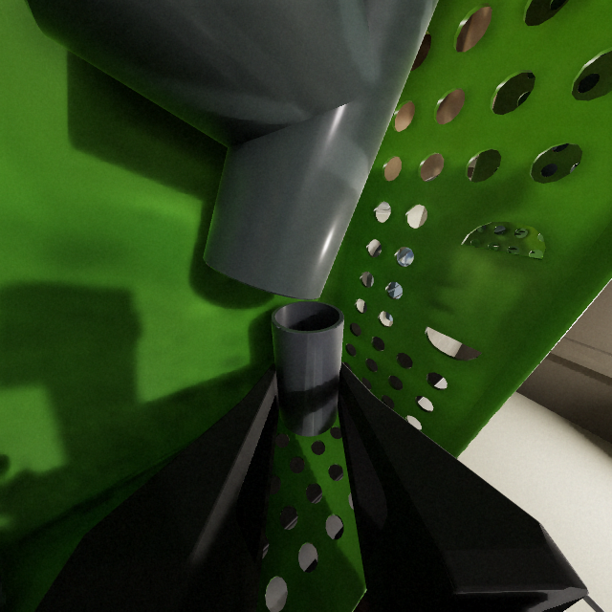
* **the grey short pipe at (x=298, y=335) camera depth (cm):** 7.4
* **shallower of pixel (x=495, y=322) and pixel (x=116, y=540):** pixel (x=116, y=540)
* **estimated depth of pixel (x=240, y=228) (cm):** 4.7
